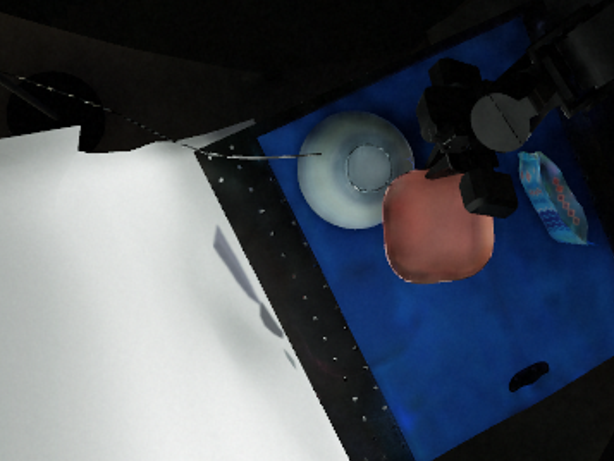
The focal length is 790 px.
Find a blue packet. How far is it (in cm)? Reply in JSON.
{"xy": [552, 188], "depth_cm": 100.5}
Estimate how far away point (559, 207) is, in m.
1.01
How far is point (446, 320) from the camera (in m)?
1.05
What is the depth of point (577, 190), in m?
1.09
